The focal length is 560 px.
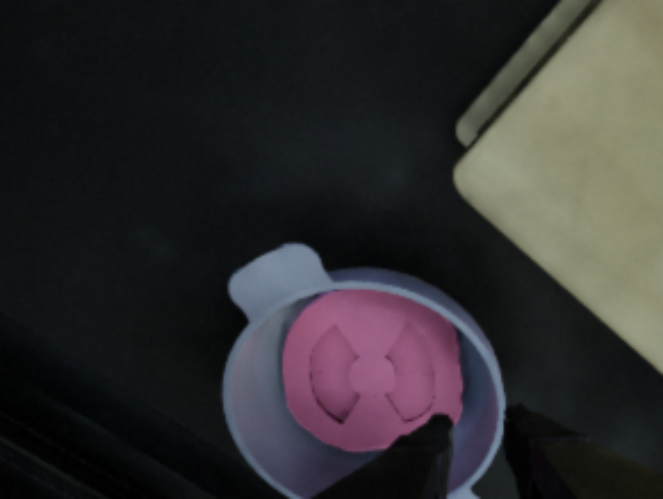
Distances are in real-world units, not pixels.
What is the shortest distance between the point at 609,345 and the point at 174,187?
0.224m

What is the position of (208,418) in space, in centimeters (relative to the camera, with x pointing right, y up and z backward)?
(-6.3, -9.3, -32.1)

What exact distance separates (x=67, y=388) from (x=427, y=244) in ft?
0.685

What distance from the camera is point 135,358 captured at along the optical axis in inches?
12.49

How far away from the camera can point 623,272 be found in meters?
0.142

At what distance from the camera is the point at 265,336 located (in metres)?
0.271

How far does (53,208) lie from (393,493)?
0.832 feet

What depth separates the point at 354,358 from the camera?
27.3cm

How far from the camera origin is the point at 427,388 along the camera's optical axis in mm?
269

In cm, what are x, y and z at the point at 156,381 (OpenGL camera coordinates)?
(-8.7, -7.2, -31.9)

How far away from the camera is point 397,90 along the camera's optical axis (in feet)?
0.816

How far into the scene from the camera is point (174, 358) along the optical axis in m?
0.313

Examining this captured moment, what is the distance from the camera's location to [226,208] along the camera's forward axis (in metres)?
0.282

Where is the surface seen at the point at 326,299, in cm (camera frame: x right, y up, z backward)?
(0.0, -2.4, -26.3)

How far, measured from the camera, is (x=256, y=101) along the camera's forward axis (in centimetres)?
26.4
